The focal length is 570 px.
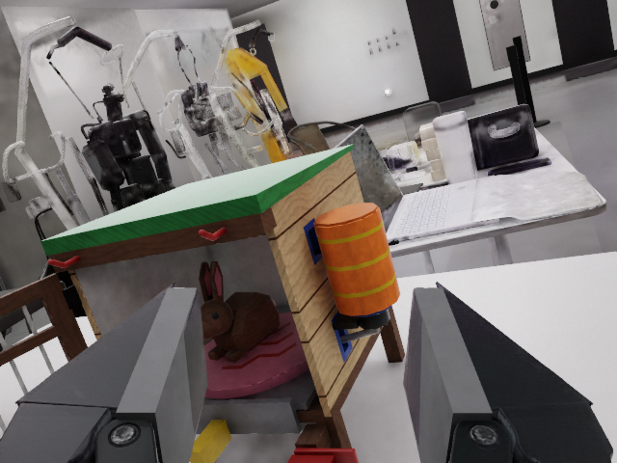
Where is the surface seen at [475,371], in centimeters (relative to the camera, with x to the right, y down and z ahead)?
(2.8, 2.3, 9.6)

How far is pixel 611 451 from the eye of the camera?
81mm

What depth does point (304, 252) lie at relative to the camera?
1.292ft

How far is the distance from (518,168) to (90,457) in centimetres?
156.0

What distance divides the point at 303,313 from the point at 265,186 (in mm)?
87

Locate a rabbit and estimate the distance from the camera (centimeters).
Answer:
[234,329], 47.6 centimeters

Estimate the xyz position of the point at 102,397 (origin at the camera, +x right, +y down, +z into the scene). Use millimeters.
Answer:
(-33, 26, 90)

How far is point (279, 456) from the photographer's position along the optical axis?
460 mm

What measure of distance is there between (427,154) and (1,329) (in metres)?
1.25

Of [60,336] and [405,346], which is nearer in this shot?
[60,336]

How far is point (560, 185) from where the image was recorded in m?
1.25

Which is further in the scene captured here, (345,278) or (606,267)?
(606,267)

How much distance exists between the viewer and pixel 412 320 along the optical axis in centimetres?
12.1

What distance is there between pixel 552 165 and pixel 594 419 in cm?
152.5

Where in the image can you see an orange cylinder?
[351,225]

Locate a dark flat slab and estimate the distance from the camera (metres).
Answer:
(510, 170), 1.518 metres

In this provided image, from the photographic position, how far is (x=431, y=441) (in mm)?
102

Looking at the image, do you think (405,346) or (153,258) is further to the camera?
(405,346)

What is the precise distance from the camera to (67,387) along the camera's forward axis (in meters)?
0.09

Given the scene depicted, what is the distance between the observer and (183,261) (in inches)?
21.93
